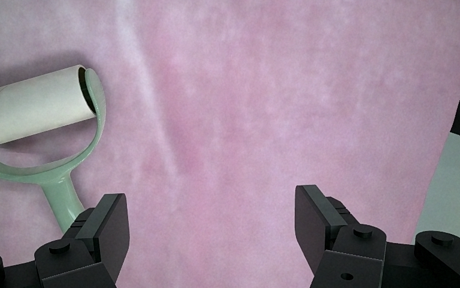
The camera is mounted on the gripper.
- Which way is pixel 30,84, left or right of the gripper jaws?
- Should be left.
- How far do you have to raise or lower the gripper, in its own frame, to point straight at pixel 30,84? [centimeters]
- You'd move 3.0 cm up.
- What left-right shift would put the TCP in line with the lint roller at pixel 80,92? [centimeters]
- It comes to 9.8 cm to the left.
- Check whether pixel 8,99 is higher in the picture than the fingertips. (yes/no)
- Yes.
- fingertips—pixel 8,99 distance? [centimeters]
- Something like 23.9 cm.
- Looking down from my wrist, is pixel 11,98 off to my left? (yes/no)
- yes
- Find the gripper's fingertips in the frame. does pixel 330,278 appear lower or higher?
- In the frame, pixel 330,278 appears lower than the gripper's fingertips.
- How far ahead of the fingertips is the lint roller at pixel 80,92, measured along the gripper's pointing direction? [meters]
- I'd say 0.180 m.
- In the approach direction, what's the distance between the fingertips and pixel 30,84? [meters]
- Pixel 30,84 is 0.188 m ahead.
